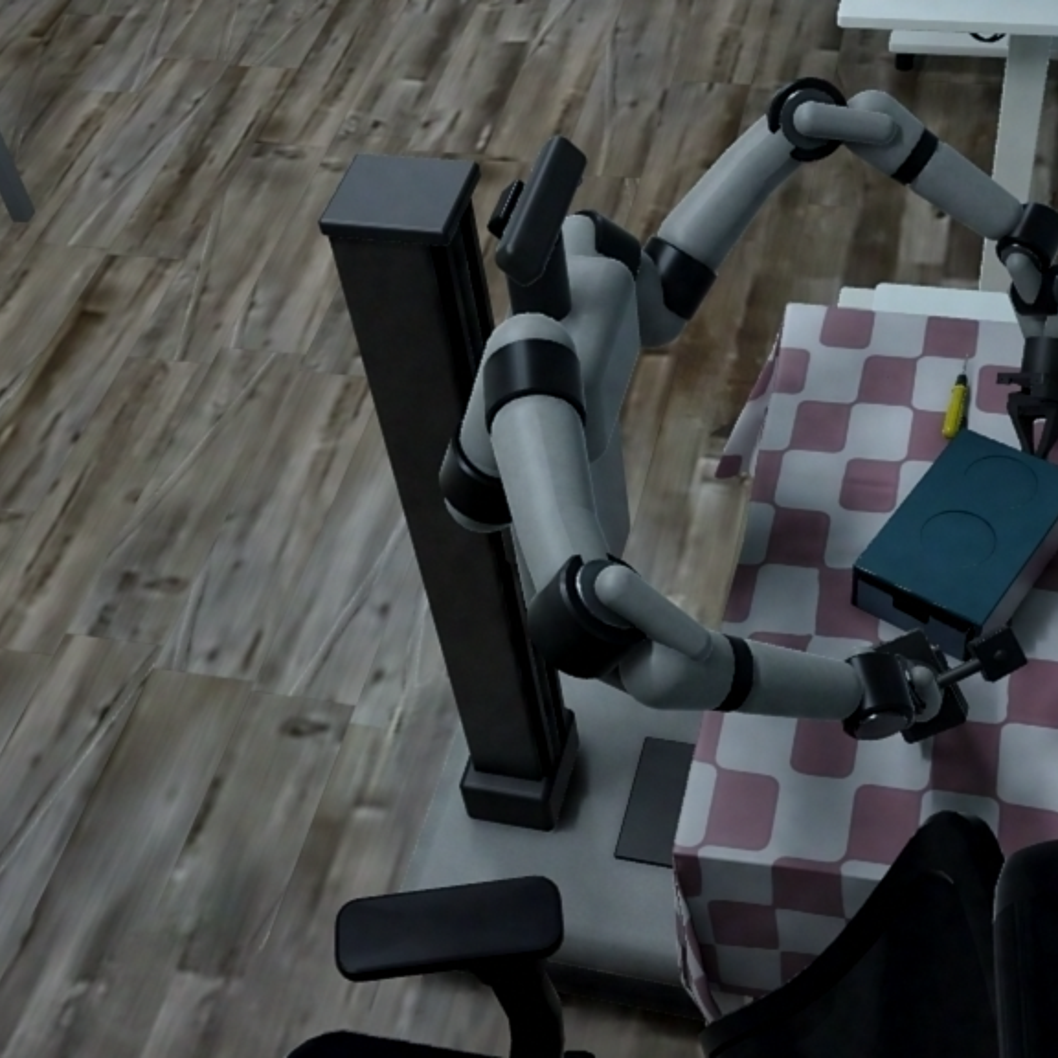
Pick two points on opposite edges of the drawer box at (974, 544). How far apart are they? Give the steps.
Actual span ≈ 16.2 cm
Endpoints: (905, 496), (1032, 585)
Apparent span = √((1032 - 905)² + (585 - 496)²) = 155 px
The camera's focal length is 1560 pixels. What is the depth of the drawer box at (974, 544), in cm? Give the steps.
Distance = focal length · actual span / apparent span = 1560 · 16.2 / 155 = 163.0 cm
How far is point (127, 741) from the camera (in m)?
2.60
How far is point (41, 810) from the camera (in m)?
2.52
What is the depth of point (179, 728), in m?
2.61
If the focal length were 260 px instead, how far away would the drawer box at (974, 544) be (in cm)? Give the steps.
Distance = focal length · actual span / apparent span = 260 · 16.2 / 155 = 27.2 cm
